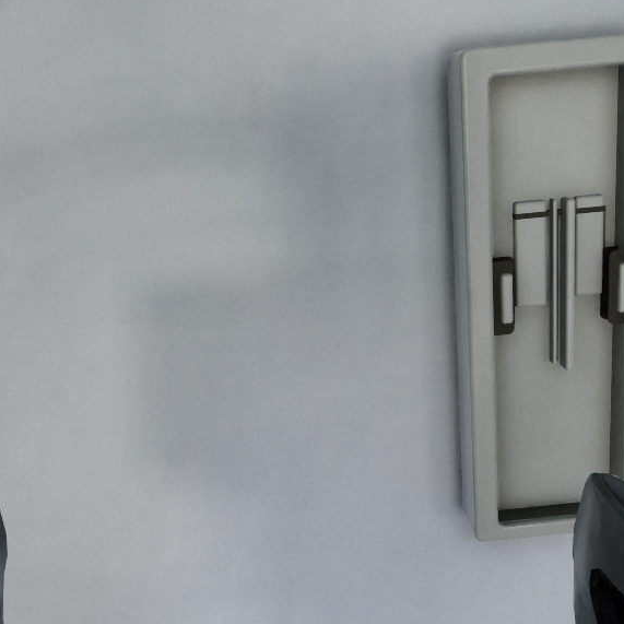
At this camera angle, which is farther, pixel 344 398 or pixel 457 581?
pixel 457 581

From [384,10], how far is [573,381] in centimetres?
13.4

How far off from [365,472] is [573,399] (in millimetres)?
75

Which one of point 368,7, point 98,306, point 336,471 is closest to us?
point 368,7

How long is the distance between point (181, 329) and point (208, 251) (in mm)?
28

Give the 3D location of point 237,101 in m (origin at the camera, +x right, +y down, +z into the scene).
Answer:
(-0.023, -0.065, 0.219)

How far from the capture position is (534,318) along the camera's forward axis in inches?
9.19

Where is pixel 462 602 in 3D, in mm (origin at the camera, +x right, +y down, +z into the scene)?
(57, 110, 272)

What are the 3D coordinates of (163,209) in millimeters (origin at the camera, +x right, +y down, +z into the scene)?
(-47, -33, 227)

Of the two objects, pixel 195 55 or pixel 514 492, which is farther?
pixel 514 492

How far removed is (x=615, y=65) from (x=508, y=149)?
1.54 inches

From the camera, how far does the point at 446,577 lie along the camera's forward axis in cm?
26.9

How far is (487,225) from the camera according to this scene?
0.21 m

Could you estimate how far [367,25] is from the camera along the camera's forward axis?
215 mm

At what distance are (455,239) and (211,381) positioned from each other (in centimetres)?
9.4

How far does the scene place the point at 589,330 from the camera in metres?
0.23

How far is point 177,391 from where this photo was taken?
24.4 cm

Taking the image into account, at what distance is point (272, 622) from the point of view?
0.27 m

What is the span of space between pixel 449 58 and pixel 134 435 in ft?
0.53

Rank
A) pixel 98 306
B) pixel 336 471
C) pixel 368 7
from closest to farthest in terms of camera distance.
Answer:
1. pixel 368 7
2. pixel 98 306
3. pixel 336 471

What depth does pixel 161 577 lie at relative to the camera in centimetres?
26.3

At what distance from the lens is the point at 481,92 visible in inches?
8.05

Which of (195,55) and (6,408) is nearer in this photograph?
(195,55)
